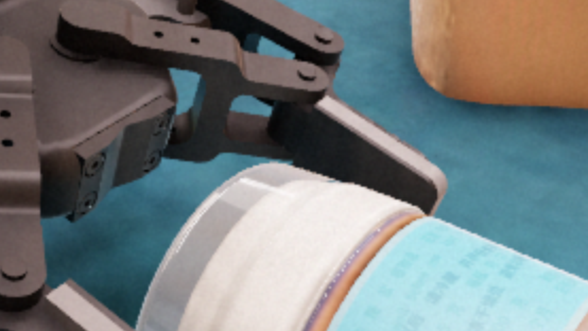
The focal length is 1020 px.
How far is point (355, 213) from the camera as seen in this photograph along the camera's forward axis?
0.662ft

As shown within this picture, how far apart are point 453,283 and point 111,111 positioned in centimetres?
8.9

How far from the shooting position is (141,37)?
0.24m

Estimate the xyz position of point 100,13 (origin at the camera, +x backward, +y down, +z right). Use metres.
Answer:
(-0.242, -0.036, -0.046)

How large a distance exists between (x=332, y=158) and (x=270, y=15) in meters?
0.05

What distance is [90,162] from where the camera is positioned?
0.22 meters

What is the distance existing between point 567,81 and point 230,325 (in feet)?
0.76

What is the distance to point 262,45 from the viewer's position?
16.57 inches

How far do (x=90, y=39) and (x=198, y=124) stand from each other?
0.04 metres

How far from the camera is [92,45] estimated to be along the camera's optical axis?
24.0 centimetres

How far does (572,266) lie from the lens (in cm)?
31.0

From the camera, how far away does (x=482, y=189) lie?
13.44 inches

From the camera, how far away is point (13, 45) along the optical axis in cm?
22.4

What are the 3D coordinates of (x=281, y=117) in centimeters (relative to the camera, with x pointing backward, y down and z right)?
(-26.3, -1.2, -0.3)

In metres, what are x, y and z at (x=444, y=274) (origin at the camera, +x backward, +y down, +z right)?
(-0.188, 0.020, 0.027)

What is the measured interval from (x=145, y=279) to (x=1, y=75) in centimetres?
9.3

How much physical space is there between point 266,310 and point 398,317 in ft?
0.08

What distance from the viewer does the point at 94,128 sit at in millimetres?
225
